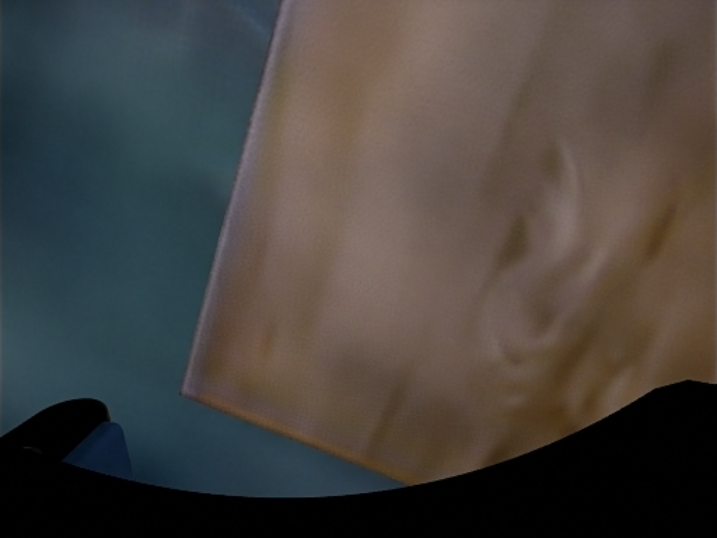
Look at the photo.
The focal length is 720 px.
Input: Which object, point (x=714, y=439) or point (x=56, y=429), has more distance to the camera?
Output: point (x=56, y=429)
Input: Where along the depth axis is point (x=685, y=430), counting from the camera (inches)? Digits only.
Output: 0.7
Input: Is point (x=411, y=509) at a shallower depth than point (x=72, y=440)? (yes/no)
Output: Yes
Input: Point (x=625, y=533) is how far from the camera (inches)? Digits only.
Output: 0.7
